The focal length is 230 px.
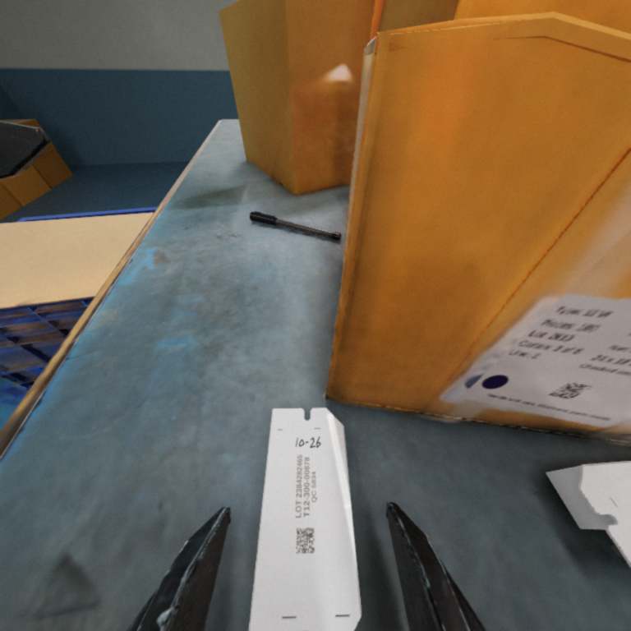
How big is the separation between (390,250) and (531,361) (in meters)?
0.086

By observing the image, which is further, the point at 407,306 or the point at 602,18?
the point at 602,18

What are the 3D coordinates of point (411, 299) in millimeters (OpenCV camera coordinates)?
(36, -6, 84)

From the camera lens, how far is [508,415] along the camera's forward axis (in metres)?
0.136

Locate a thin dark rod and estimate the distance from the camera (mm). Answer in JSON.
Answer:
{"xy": [334, 235], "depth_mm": 296}

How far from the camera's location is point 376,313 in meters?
0.092

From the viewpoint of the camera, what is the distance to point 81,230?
2.157ft

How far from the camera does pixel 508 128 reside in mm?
47

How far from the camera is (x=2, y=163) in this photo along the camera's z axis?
0.419 feet

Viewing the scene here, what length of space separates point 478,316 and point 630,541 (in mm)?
117

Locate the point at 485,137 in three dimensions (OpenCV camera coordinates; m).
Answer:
(0.036, -0.038, 0.048)

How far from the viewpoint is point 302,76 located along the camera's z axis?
303mm

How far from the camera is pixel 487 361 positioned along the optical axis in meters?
0.102

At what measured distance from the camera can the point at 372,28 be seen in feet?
0.808

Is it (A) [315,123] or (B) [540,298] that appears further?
(A) [315,123]

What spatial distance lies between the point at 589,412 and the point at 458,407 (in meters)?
0.061

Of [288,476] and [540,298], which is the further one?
[288,476]

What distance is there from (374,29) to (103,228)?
0.810 metres
